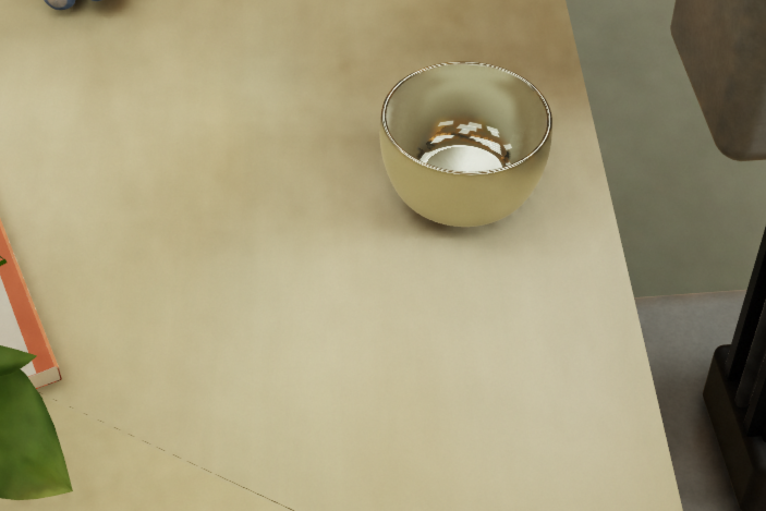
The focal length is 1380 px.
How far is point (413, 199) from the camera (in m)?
0.891
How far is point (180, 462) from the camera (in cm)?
78.8
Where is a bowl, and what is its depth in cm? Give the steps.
Position in the image: (491, 156)
Edge pixels: (380, 143), (551, 143)
Span in pixels = 551 - 380 = 171 px
True span ≈ 10.8 cm
Distance from the camera = focal length · true span / span in pixels = 1380 · 10.8 / 171 = 87.2 cm
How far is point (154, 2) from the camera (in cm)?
109.2
